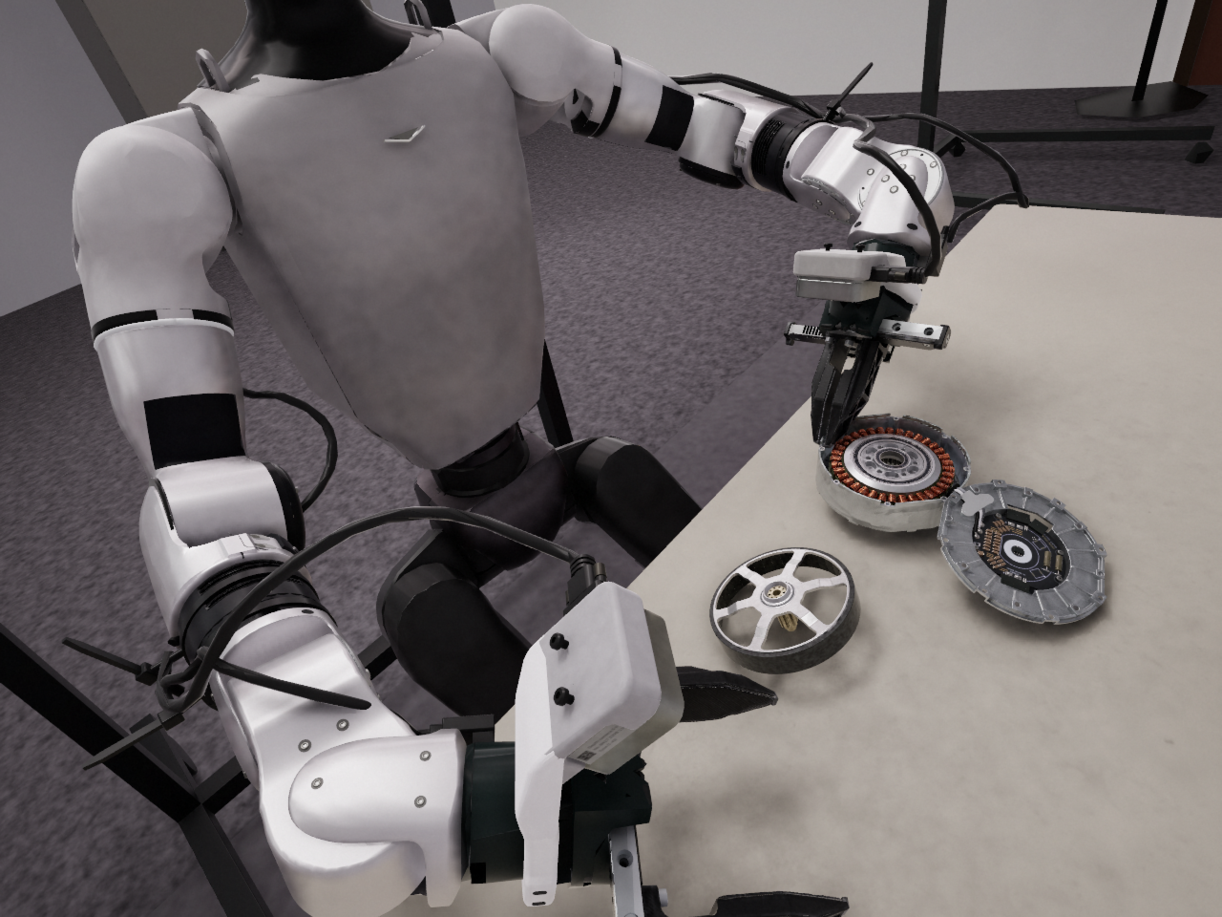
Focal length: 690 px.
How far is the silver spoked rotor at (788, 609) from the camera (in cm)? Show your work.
True size ≈ 8.3 cm
Edge pixels: (715, 634), (855, 587)
Size in the image = √((855 - 715)² + (634 - 587)²) = 148 px
Depth = focal length × true size / size in the image = 690 × 8.3 / 148 = 38.7 cm
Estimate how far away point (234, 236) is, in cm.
44.2
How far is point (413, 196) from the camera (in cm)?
43.4
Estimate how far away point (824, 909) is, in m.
0.246
